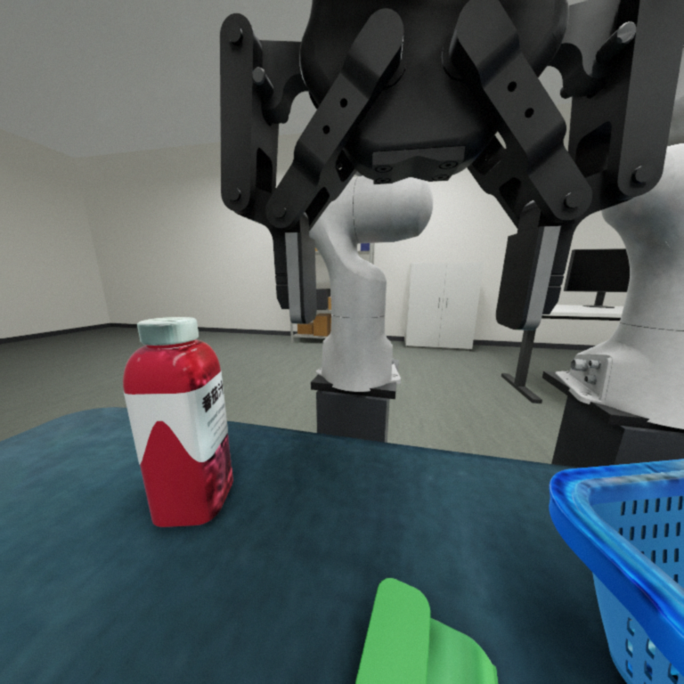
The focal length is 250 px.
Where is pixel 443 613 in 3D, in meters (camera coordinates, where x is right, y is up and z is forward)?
(0.068, -0.180, 0.165)

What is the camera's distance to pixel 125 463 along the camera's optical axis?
29.8 cm

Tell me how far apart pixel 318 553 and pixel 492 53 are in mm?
291

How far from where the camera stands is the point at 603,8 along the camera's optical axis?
75 millimetres

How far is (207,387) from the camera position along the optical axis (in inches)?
8.22

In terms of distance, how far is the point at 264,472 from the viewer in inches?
11.25

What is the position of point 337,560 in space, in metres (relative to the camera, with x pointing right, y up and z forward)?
(-0.004, -0.172, 0.196)

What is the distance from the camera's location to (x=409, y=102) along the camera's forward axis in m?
0.082

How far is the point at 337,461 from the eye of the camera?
0.304 meters

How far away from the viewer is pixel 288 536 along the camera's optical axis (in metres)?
0.214

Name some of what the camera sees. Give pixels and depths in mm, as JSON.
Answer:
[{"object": "red bottle", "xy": [182, 387], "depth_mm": 190}]

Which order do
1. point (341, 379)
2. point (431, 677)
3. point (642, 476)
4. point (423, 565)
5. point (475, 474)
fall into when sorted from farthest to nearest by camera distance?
point (341, 379) > point (475, 474) > point (423, 565) > point (642, 476) > point (431, 677)

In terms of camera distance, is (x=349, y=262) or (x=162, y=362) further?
(x=349, y=262)

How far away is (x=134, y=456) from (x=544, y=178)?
1.458ft

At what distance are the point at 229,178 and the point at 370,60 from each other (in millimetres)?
60

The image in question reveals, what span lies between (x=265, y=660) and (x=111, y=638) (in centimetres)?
9.8

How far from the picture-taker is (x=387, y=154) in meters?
0.088

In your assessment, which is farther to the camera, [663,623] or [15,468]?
[15,468]
